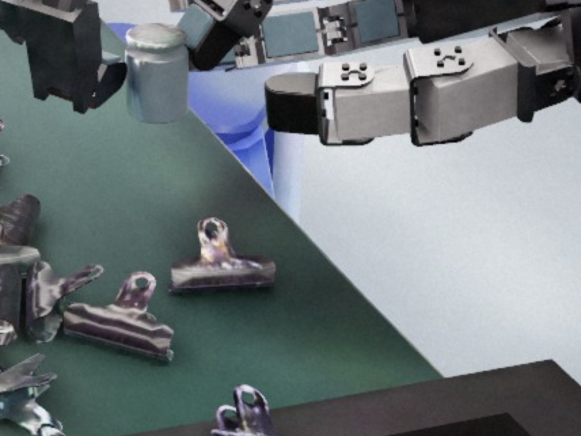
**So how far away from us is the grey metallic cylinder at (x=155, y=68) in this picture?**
79.4 cm

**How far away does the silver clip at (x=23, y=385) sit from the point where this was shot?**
72.2 cm

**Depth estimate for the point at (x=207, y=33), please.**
80.4 cm

